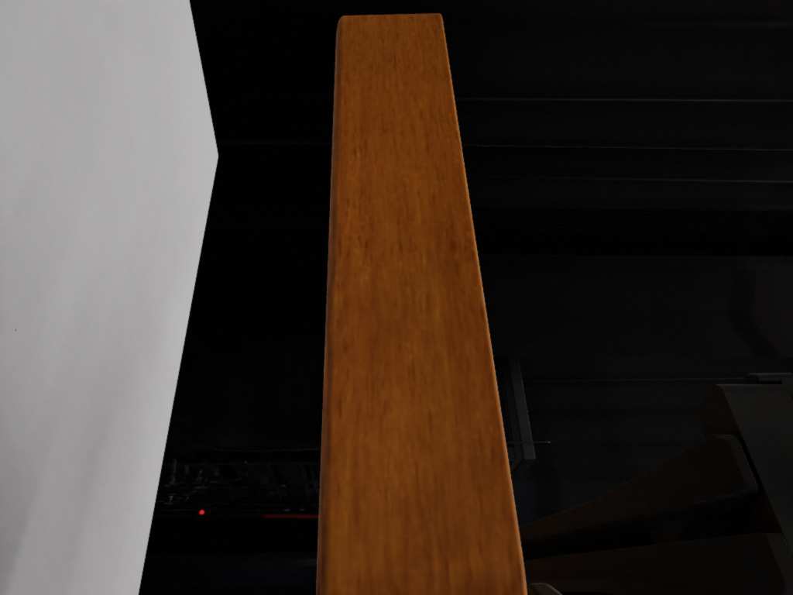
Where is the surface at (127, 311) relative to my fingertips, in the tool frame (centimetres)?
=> In the gripper frame, the offset from the fingertips to the surface at (127, 311) is 14.0 cm left, 6.4 cm down and 34.5 cm forward.
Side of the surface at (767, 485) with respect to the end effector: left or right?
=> The answer is right.
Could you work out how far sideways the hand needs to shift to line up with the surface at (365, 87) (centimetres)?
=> 0.2 cm right, more or less.
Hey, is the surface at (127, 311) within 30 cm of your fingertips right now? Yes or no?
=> no
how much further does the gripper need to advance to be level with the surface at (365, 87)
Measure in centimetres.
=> 3.9 cm or so.
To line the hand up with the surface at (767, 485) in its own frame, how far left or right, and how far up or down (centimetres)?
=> Move the gripper 11.5 cm right and 3.3 cm down.
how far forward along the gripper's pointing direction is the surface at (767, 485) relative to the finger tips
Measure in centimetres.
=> Still 8.2 cm.
